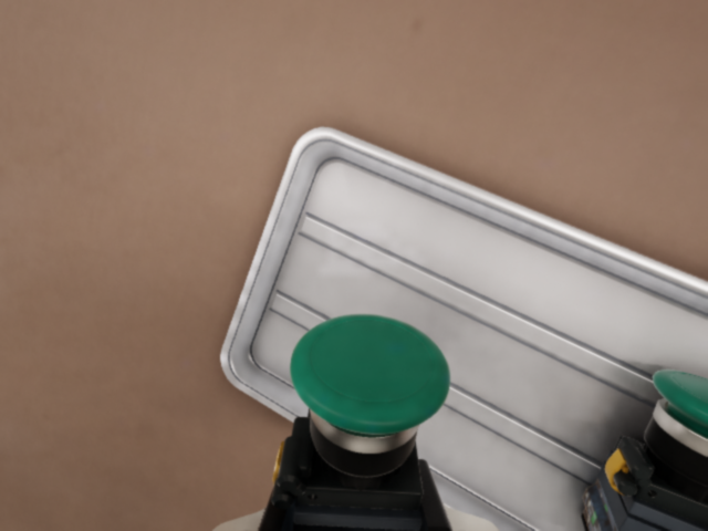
Could you estimate how far the green button @ (354, 476) is from the camera?
(1) 468 mm (2) 100 mm (3) 216 mm
2
What distance is the surface at (138, 455) from the camera at?
(1) 257 mm (2) 167 mm (3) 109 mm
1
which is nearer, the surface at (61, 342) or the surface at (344, 528)
(1) the surface at (344, 528) (2) the surface at (61, 342)
1
What's the distance between the surface at (294, 354) and the surface at (37, 487)?
(1) 569 mm (2) 328 mm
2
From the camera, how far is the surface at (294, 354)?
(1) 208 mm (2) 445 mm (3) 98 mm
3
Find the depth of the surface at (222, 337).
(1) 226 mm (2) 485 mm
1
Does the surface at (37, 487) lie beyond 130 mm of the camera?
(1) No (2) Yes
2
Is it more than 600 mm from the camera to the surface at (20, 462)?
(1) Yes (2) No
2
